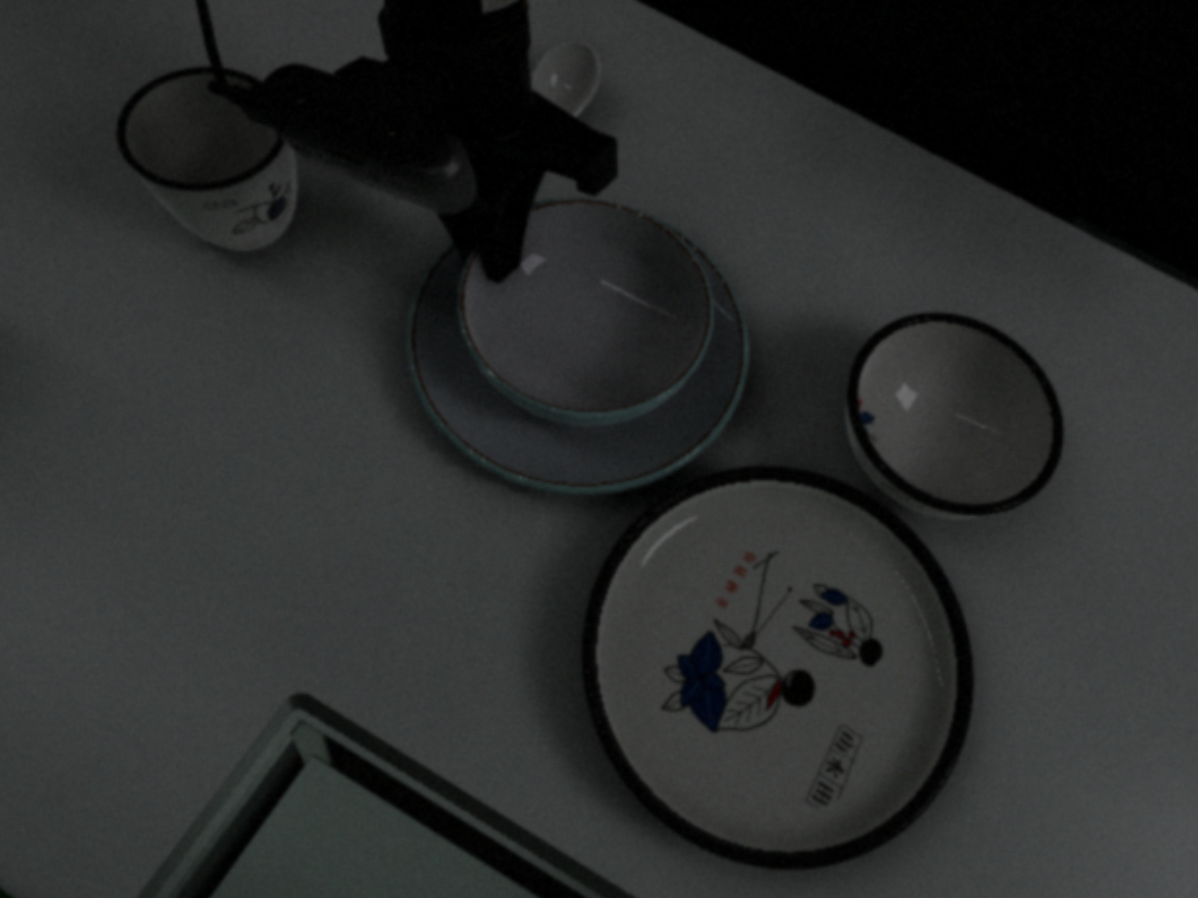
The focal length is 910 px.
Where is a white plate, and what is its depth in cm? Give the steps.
Pixel: (740, 671)
Endpoints: (778, 466), (778, 868)
Apparent size = 868 - 466 = 402 px
Actual size ≈ 18.7 cm
Depth = focal length · actual size / apparent size = 910 · 18.7 / 402 = 42.3 cm
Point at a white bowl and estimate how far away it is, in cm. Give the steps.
Pixel: (957, 440)
Endpoints: (845, 415), (1062, 415)
Apparent size = 1062 - 845 = 217 px
Actual size ≈ 11.5 cm
Depth = focal length · actual size / apparent size = 910 · 11.5 / 217 = 48.2 cm
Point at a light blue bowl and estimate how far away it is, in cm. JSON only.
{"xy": [622, 318], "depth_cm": 50.3}
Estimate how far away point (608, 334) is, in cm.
49.9
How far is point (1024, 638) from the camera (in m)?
0.474
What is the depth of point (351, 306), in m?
0.496
